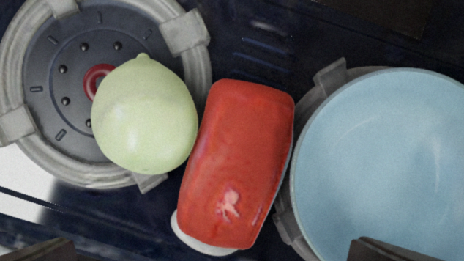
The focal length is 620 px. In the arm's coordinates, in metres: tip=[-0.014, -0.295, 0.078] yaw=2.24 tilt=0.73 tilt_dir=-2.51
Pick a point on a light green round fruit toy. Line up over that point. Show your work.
Light green round fruit toy: pixel (161, 109)
Where the gripper would land: (200, 213)
Error right in the image: about -0.012 m
Error up in the image: about 0.033 m
Image right, in the arm's axes = (cos(yaw), sin(yaw)) = (cos(2.24), sin(2.24)) = (-0.620, 0.784)
Image up, in the arm's axes = (-sin(yaw), cos(yaw)) = (-0.784, -0.620)
Move = error right * image right + error up * image up = -0.012 * (-0.620, 0.784) + 0.033 * (-0.784, -0.620) = (-0.018, -0.030) m
Target = tip + move = (-0.014, -0.295) + (-0.018, -0.030) = (-0.032, -0.325) m
Length of the move = sqrt((-0.018)^2 + (-0.030)^2) = 0.035 m
Already lined up (within 0.02 m)? 0.035 >= 0.02, so no
